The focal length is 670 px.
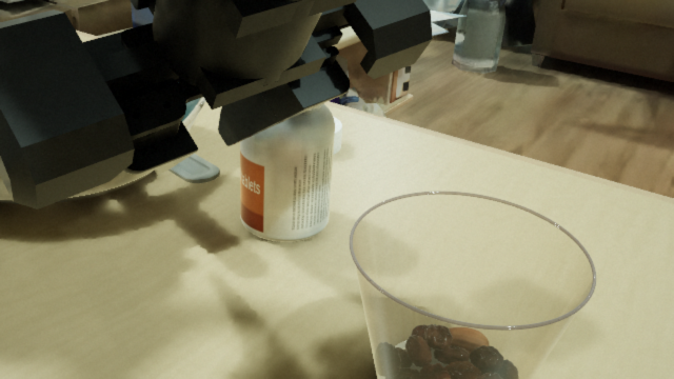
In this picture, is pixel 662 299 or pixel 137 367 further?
pixel 662 299

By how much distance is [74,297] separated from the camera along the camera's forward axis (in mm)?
315

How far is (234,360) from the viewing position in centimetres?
28.5

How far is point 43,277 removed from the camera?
1.072 ft

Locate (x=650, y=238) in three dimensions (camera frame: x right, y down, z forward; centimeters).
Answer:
(18.4, 2.9, 39.7)

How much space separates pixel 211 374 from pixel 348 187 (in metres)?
0.180

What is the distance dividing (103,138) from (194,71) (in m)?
0.041

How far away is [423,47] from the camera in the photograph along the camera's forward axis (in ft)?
0.993

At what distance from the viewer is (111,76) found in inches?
9.16

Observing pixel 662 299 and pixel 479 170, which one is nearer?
pixel 662 299

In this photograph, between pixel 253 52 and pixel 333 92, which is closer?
pixel 253 52

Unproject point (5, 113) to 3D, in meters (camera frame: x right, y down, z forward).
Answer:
(-0.102, -0.024, 0.208)

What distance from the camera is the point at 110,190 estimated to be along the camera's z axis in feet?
1.316

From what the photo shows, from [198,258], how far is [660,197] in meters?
0.303

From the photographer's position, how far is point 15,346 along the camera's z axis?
0.284 metres

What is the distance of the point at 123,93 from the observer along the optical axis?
245 millimetres
